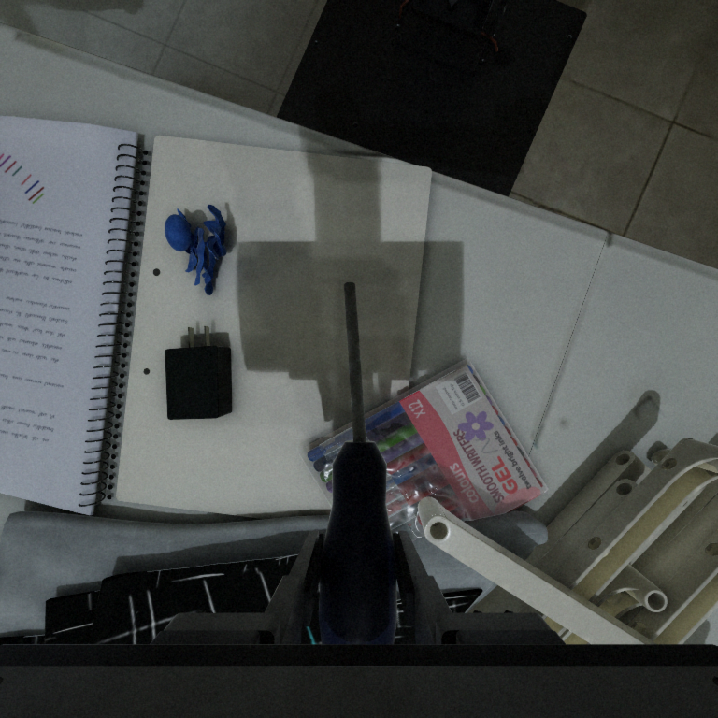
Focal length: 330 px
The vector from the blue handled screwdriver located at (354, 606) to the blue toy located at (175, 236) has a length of 23.5 centimetres.
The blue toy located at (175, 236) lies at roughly 22.0 centimetres from the camera.
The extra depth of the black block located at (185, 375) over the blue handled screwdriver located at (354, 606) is 11.0 centimetres.
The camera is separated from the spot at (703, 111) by 102.8 centimetres.
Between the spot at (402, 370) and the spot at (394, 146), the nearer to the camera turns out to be the spot at (402, 370).
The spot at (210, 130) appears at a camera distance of 26.8 centimetres.
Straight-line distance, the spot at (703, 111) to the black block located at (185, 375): 165.0 centimetres.
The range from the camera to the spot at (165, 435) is 26.3 centimetres.
